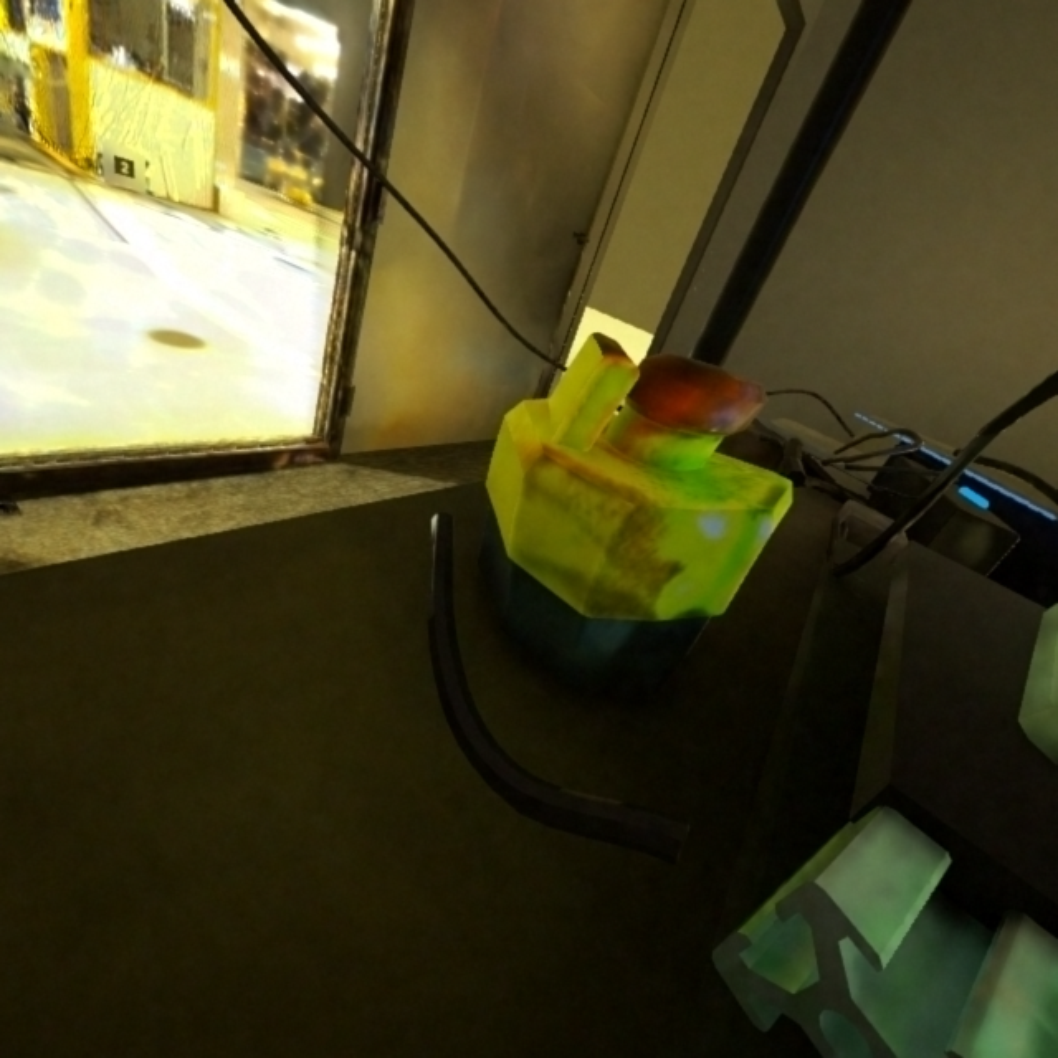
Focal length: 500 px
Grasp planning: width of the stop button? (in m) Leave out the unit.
0.077
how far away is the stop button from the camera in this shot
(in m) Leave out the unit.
0.114
